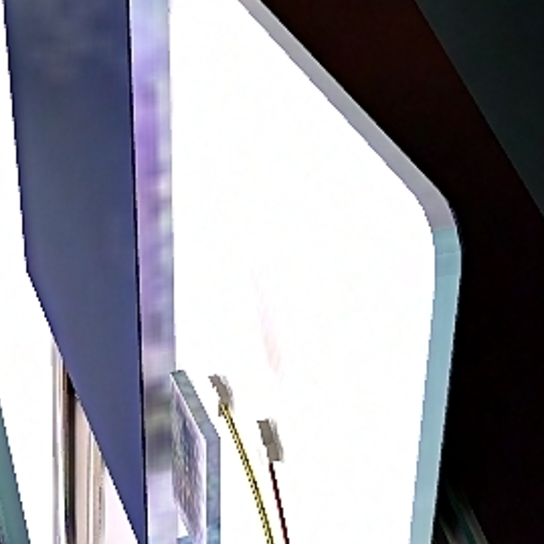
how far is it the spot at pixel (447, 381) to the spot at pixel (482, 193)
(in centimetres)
6 centimetres
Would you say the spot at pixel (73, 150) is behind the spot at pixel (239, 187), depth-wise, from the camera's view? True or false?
true
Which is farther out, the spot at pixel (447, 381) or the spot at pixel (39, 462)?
the spot at pixel (39, 462)
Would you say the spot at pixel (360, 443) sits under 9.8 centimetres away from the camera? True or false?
false
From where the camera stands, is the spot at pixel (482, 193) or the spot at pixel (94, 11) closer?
the spot at pixel (482, 193)
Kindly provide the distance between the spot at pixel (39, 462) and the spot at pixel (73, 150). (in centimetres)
26 centimetres
